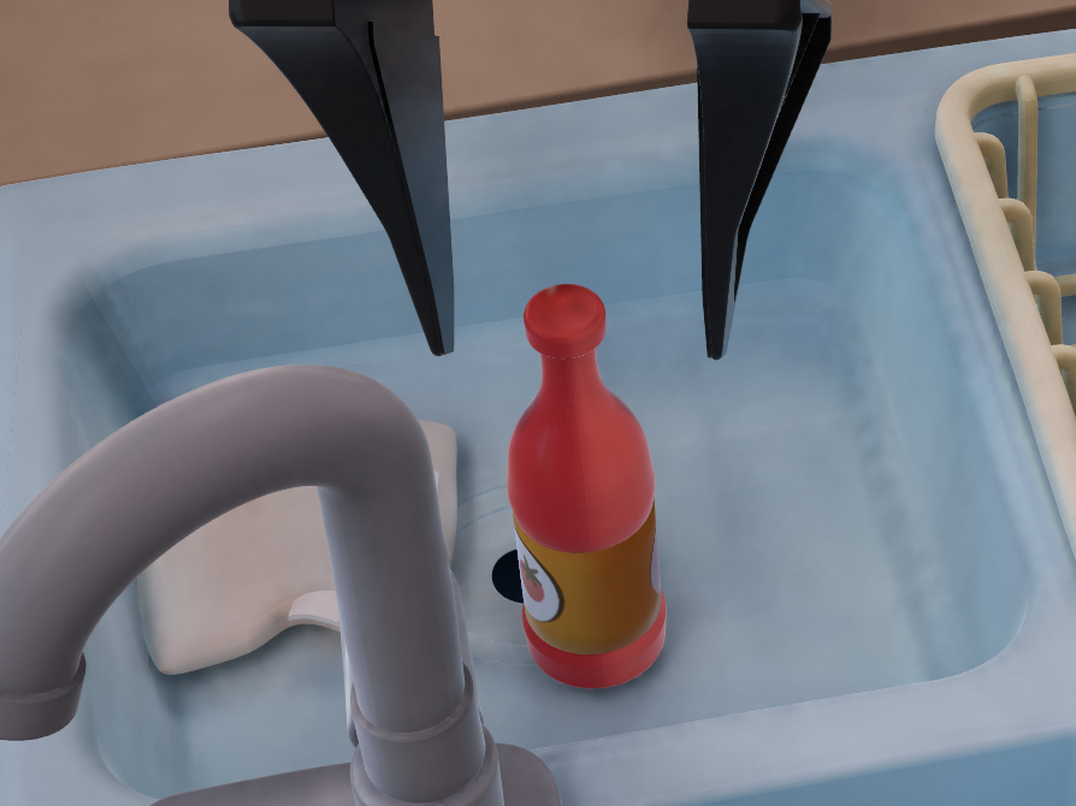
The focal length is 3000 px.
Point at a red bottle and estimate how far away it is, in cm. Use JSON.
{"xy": [574, 562], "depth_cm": 66.0}
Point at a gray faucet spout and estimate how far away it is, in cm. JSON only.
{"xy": [205, 473], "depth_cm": 45.3}
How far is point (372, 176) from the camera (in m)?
0.617
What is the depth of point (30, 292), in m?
0.711
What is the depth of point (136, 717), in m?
0.666
